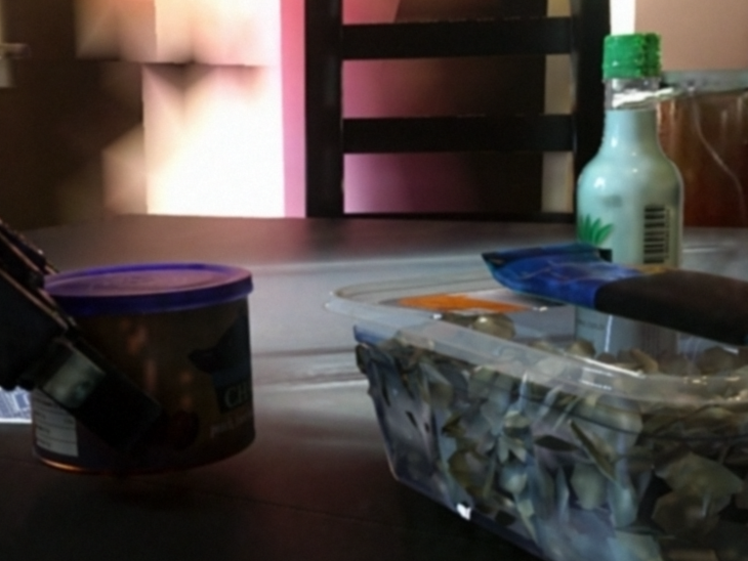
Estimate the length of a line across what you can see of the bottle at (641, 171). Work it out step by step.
True span ≈ 4.3 cm
Edges: (582, 170), (680, 173)
Span in the image = √((680 - 582)² + (173 - 170)²) = 98 px
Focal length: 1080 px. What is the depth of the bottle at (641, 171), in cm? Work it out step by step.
Distance = focal length · true span / span in the image = 1080 · 4.3 / 98 = 47.4 cm
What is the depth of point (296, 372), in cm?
56.7
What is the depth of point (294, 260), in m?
0.98
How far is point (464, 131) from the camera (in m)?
1.45
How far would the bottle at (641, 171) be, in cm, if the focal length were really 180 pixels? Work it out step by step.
Distance = focal length · true span / span in the image = 180 · 4.3 / 98 = 7.9 cm
